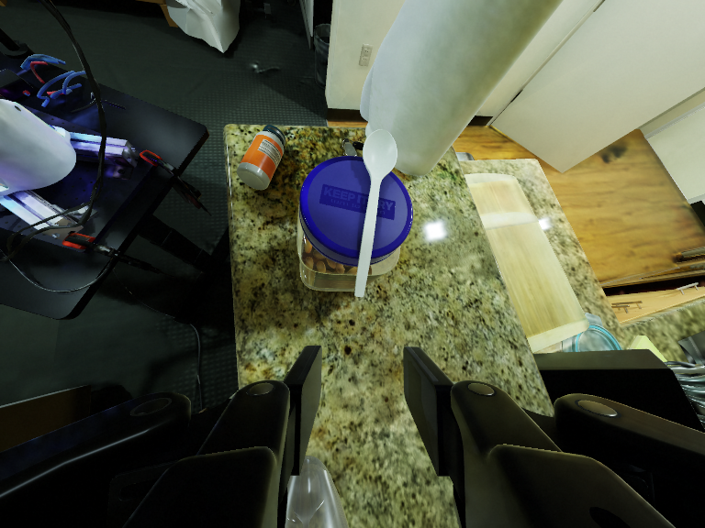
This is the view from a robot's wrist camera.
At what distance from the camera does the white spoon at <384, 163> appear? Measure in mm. 219 mm
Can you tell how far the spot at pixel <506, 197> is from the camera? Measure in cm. 62.3 cm
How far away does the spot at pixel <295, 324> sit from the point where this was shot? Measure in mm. 322 mm
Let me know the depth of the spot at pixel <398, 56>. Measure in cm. 32.0 cm
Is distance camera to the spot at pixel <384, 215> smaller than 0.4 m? yes
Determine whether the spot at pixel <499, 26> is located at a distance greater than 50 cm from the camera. no
